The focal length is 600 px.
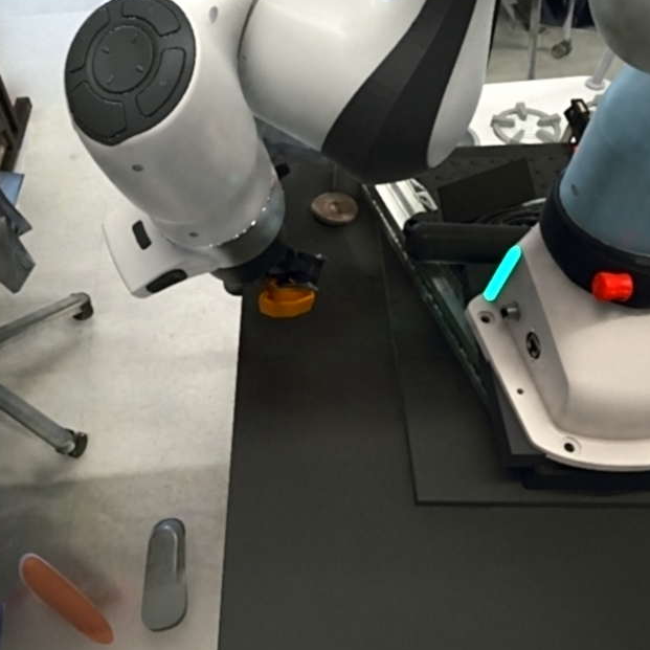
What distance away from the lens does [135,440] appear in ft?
4.35

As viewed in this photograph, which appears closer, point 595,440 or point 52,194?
point 595,440

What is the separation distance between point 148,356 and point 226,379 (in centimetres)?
21.0

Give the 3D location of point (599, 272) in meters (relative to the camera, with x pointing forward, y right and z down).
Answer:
(0.455, 0.193, -0.038)

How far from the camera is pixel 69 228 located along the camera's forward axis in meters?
1.70

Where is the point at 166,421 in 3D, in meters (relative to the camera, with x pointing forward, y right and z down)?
(1.358, -0.365, 0.220)

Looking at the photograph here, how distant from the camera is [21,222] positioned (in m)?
1.09

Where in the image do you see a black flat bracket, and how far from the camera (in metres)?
[456,210], 0.708 metres

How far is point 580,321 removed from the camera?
0.48 metres

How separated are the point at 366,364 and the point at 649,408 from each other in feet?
0.82

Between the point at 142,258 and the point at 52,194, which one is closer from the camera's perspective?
the point at 142,258

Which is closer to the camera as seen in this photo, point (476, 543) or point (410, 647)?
point (410, 647)

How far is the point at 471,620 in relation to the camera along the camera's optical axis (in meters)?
0.50

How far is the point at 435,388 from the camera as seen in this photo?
1.991 feet

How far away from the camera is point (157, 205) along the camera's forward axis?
316 millimetres

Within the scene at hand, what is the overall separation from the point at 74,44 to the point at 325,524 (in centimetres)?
42.0

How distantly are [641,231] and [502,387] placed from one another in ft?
0.55

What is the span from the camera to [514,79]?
2.21m
